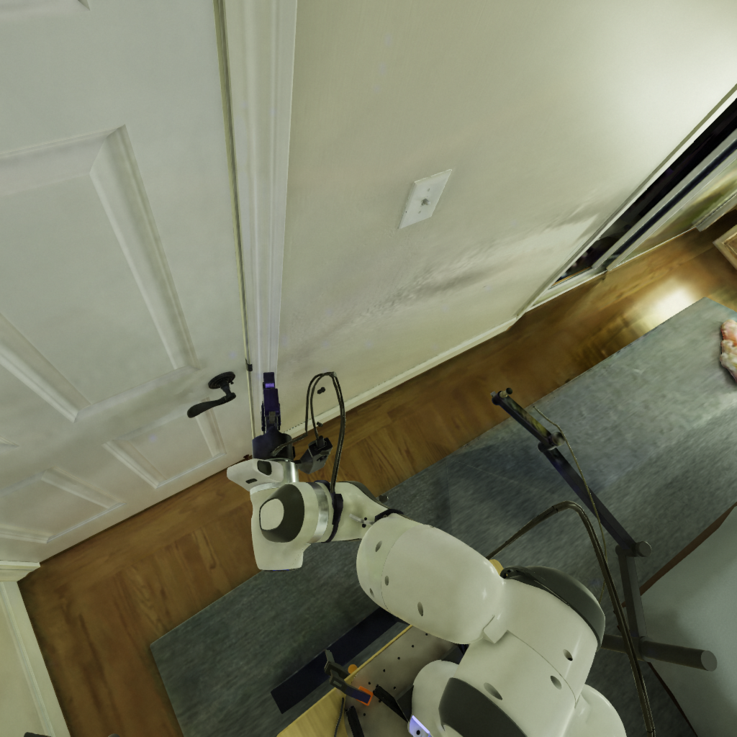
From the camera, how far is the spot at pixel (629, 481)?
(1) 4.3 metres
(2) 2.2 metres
2
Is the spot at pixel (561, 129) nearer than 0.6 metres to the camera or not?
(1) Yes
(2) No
2
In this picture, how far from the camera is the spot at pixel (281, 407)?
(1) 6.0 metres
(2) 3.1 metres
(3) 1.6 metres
3
